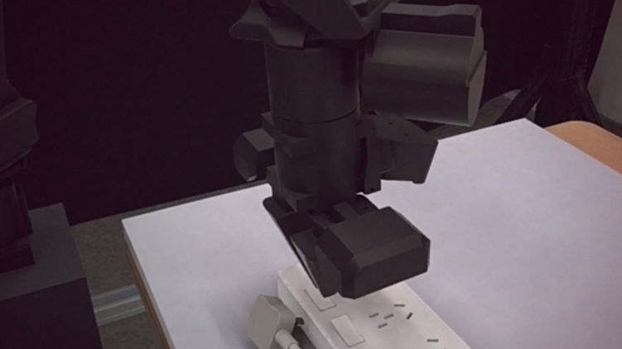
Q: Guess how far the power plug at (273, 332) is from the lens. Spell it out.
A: Fifty-two centimetres.
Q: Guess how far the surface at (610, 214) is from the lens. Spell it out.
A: Sixty-eight centimetres.
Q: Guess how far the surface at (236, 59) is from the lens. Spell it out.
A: One hundred seventy-nine centimetres.
